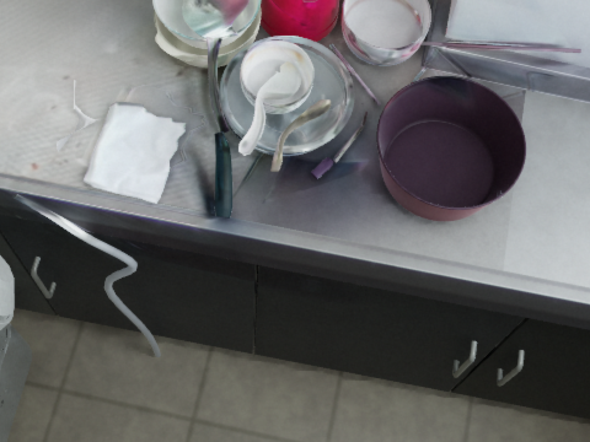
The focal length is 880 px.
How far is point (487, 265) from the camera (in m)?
1.23
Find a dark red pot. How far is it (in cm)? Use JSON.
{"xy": [435, 158], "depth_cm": 129.0}
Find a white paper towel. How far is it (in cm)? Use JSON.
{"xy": [144, 173], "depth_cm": 124.7}
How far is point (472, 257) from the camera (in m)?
1.24
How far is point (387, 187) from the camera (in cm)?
125.1
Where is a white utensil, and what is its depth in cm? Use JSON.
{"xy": [284, 80], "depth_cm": 127.6}
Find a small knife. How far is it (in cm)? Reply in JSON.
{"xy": [343, 149], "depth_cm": 128.4}
